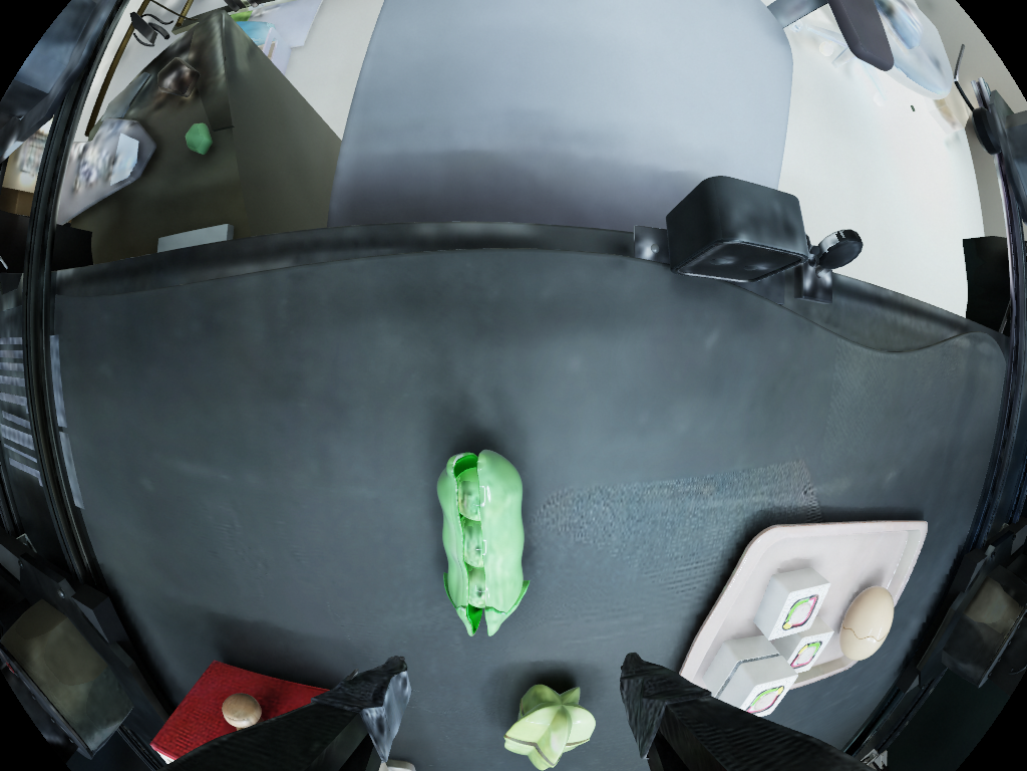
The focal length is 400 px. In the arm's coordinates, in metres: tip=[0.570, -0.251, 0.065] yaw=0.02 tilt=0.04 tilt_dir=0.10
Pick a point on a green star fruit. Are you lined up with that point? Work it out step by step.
Green star fruit: at (552, 726)
Spot straight below the gripper: (506, 558)
Gap right in the image ≈ 0.022 m
Gap up in the image ≈ -0.109 m
Image right, in the arm's axes = (cos(yaw), sin(yaw)) = (cos(0.02), sin(0.02)) = (1.000, 0.020)
Image up, in the arm's axes = (-sin(yaw), cos(yaw)) = (-0.020, 1.000)
Move = gap right × image right + gap up × image up = 0.022 × (1.000, 0.020) + (-0.109) × (-0.020, 1.000) = (0.024, -0.109) m
Target = tip + move = (0.570, -0.251) + (0.024, -0.109) = (0.594, -0.360) m
Length of the move = √(0.024² + (-0.109)²) = 0.112 m
Lined up (within 0.02 m)? 0.112 ≥ 0.02, so no
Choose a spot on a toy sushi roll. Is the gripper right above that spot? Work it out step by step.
Toy sushi roll: at (756, 691)
Spot straight below the gripper: (506, 558)
Gap right in the image ≈ 0.137 m
Gap up in the image ≈ -0.102 m
Image right, in the arm's axes = (cos(yaw), sin(yaw)) = (cos(0.02), sin(0.02)) = (1.000, 0.020)
Image up, in the arm's axes = (-sin(yaw), cos(yaw)) = (-0.020, 1.000)
Move = gap right × image right + gap up × image up = 0.137 × (1.000, 0.020) + (-0.102) × (-0.020, 1.000) = (0.139, -0.099) m
Target = tip + move = (0.570, -0.251) + (0.139, -0.099) = (0.709, -0.350) m
Length of the move = √(0.139² + (-0.099)²) = 0.171 m
Lined up (within 0.02 m)? 0.171 ≥ 0.02, so no
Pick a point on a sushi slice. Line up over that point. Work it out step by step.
Sushi slice: at (792, 593)
Spot straight below the gripper: (506, 558)
Gap right in the image ≈ 0.158 m
Gap up in the image ≈ -0.050 m
Image right, in the arm's axes = (cos(yaw), sin(yaw)) = (cos(0.02), sin(0.02)) = (1.000, 0.020)
Image up, in the arm's axes = (-sin(yaw), cos(yaw)) = (-0.020, 1.000)
Move = gap right × image right + gap up × image up = 0.158 × (1.000, 0.020) + (-0.050) × (-0.020, 1.000) = (0.159, -0.047) m
Target = tip + move = (0.570, -0.251) + (0.159, -0.047) = (0.729, -0.298) m
Length of the move = √(0.159² + (-0.047)²) = 0.166 m
Lined up before the move (within 0.02 m)? 0.166 ≥ 0.02, so no
